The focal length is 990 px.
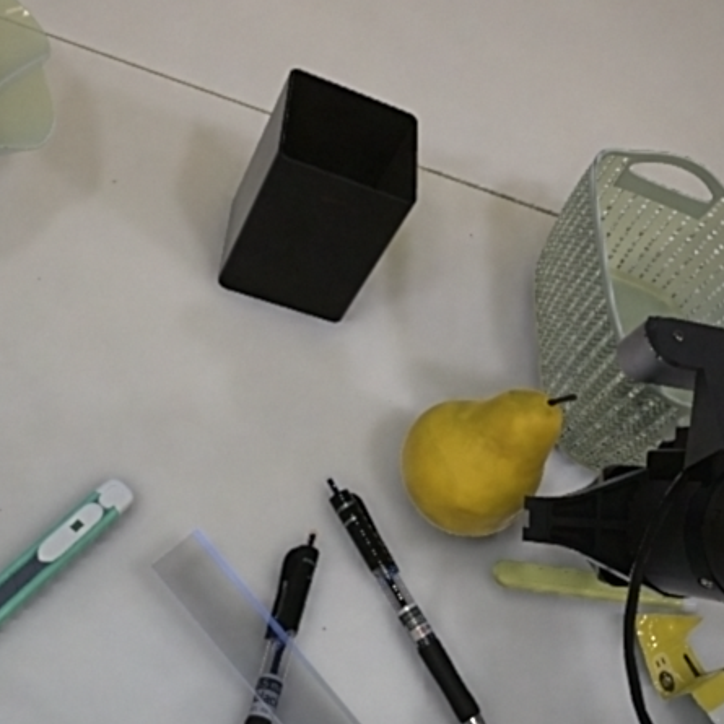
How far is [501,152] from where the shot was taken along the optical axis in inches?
29.26

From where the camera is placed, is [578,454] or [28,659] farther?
[578,454]

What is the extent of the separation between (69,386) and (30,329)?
0.118 feet

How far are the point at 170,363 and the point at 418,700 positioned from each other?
20.4cm

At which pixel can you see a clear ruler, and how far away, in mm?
(228, 630), 421 mm

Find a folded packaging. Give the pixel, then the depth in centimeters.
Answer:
(671, 677), 51.6 centimeters

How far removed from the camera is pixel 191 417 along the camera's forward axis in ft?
1.63

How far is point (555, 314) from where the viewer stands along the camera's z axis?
601 millimetres

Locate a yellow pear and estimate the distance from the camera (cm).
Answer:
(462, 464), 47.7 cm

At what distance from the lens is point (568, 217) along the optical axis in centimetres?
61.5

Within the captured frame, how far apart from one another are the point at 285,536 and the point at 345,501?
0.03 m

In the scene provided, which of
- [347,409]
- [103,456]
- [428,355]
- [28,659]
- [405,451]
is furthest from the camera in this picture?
[428,355]

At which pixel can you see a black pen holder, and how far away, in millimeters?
(311,183), 489 millimeters

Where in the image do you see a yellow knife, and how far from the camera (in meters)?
[575, 588], 0.517 meters

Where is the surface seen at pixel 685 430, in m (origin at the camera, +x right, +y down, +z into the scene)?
(0.139, 0.029, 0.419)

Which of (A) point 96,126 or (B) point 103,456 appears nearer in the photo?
(B) point 103,456

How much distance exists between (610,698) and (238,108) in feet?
1.38

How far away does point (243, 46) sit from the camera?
0.69 m

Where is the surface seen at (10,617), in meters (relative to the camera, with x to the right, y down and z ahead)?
(-0.140, 0.102, 0.407)

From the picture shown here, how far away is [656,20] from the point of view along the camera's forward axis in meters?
0.99

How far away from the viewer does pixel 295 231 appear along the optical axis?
515 millimetres

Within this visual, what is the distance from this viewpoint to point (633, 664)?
1.190 feet
